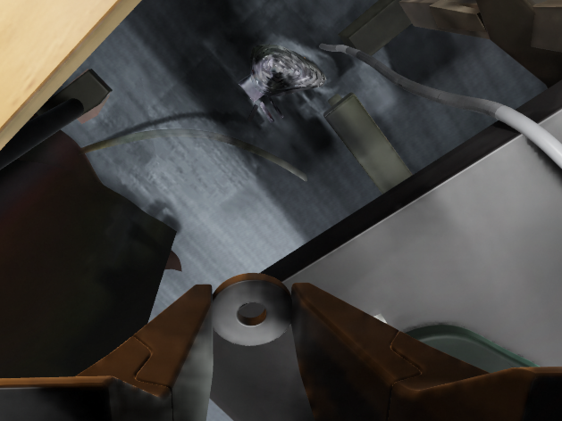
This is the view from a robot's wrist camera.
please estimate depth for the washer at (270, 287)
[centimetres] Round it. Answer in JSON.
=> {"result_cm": 11}
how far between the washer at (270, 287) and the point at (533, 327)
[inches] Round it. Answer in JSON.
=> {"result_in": 5}
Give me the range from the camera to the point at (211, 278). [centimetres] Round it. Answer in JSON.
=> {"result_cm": 117}
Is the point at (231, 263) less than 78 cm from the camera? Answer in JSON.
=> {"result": false}
